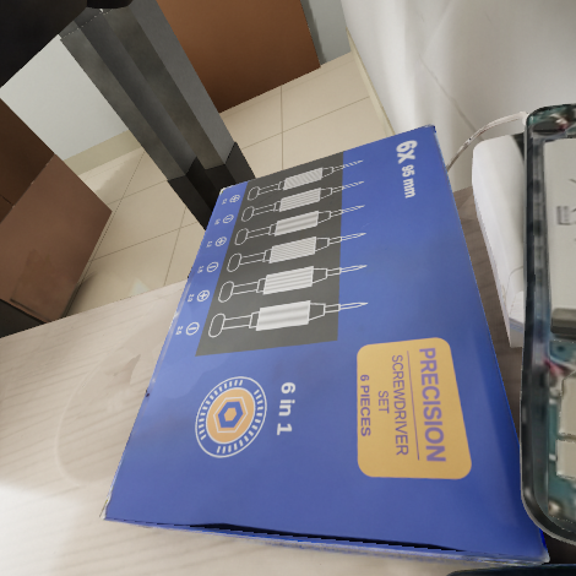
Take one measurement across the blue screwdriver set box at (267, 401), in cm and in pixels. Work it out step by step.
Actual span ≈ 15.4 cm
Opposite edges: (128, 438), (492, 342)
Span in pixels = √((492 - 128)² + (438 - 342)²) = 376 px
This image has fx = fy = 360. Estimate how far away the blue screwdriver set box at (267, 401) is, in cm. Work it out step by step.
Distance = focal length · actual span / span in pixels = 360 · 15.4 / 376 = 14.7 cm
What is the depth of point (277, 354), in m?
0.156
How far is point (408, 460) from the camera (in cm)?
11.2
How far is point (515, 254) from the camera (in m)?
0.122
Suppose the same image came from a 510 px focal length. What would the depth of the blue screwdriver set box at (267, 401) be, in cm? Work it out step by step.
Distance = focal length · actual span / span in pixels = 510 · 15.4 / 376 = 20.9 cm
